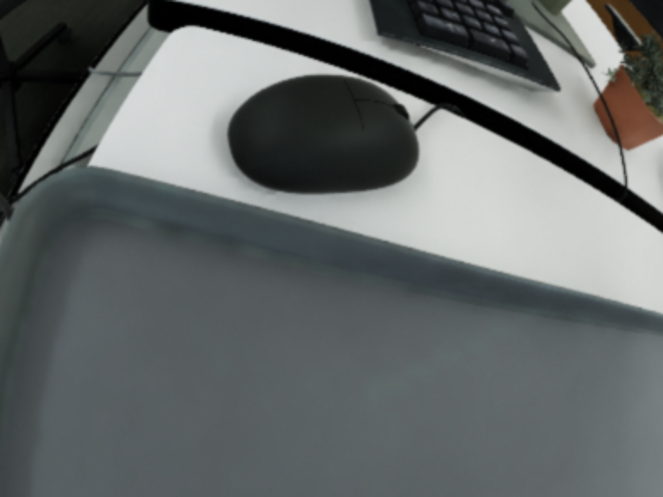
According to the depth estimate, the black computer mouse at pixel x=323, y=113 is 0.156 m from the camera.
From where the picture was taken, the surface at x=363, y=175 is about 0.173 m away.
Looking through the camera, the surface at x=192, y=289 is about 0.142 m away.
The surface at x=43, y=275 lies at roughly 0.121 m from the camera.
